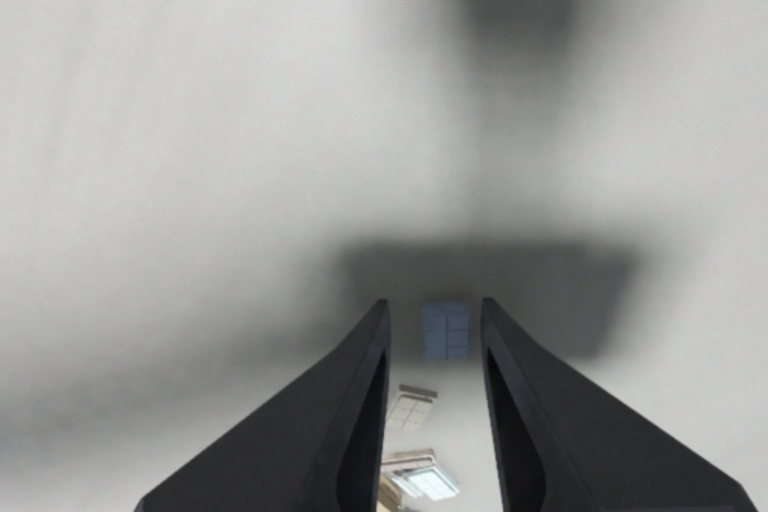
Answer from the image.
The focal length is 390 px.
For alignment with point (383, 478), the direction of travel is left.
Point (441, 477) lies at roughly 191 mm from the camera.
Counting only the direction the gripper points, point (383, 478) is ahead of the jaw tips by 8 mm.
To be in line with point (441, 477), the fingertips should slide 3 mm to the right.
